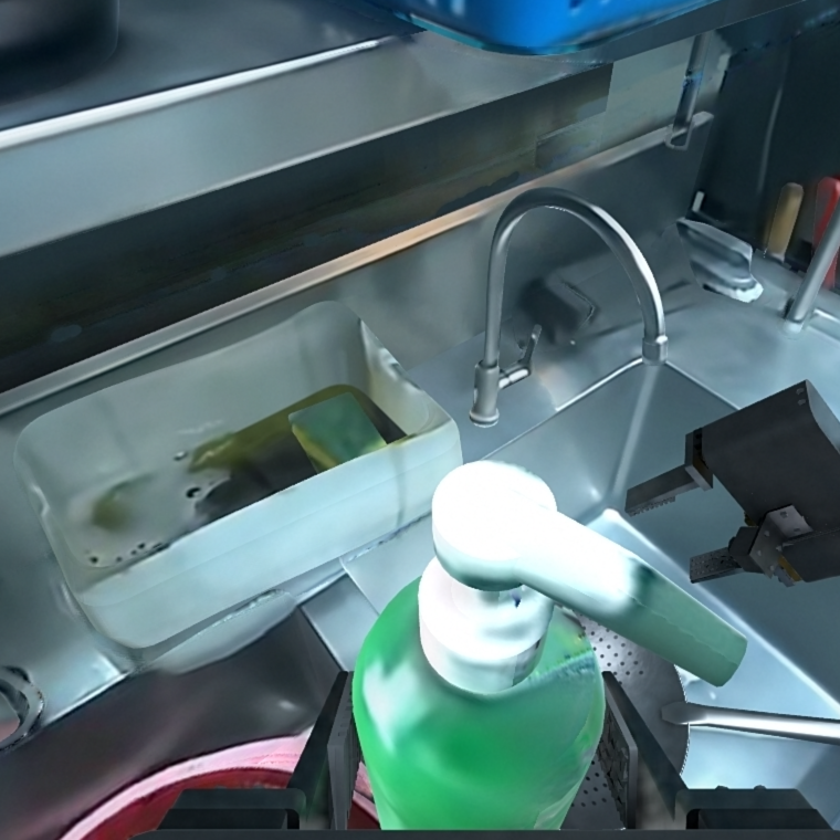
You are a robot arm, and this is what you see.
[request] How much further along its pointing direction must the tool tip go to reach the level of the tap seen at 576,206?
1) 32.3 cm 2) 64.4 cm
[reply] 1
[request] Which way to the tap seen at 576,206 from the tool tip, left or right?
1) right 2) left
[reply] 1
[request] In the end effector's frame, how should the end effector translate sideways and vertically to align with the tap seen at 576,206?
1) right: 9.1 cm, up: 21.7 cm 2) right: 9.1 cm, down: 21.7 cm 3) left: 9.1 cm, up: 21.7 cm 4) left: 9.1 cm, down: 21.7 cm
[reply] 1
